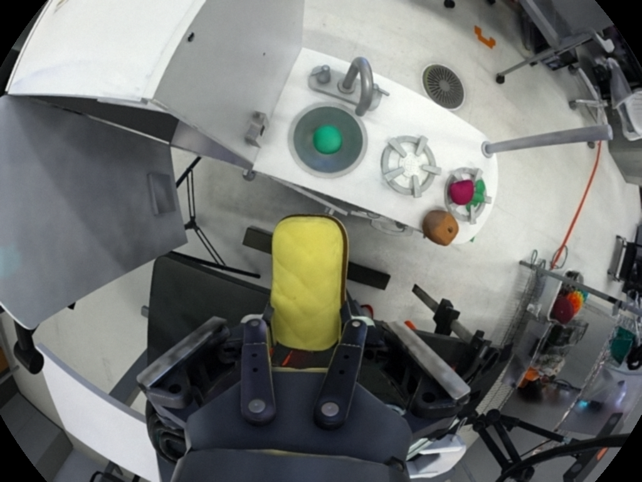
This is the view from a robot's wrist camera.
The camera is separated from the surface at (167,55) by 10.3 cm.
Of the pair the pink plush beet at (463,198) and the grey tap spout at (366,103), the one farther out is the pink plush beet.
For the grey panel at (245,172) versus the surface at (348,322), the deeper object is the grey panel at (245,172).
The range from the camera to the surface at (212,403) is 7.6 cm.
The estimated depth of the surface at (189,10) from the camera is 9.7 cm.
The straight-line distance between the grey tap spout at (366,103) and the surface at (348,322) is 34.4 cm.
The surface at (428,169) is at a depth of 49.2 cm.
The distance between the camera and the surface at (417,155) comes out to 48.9 cm.
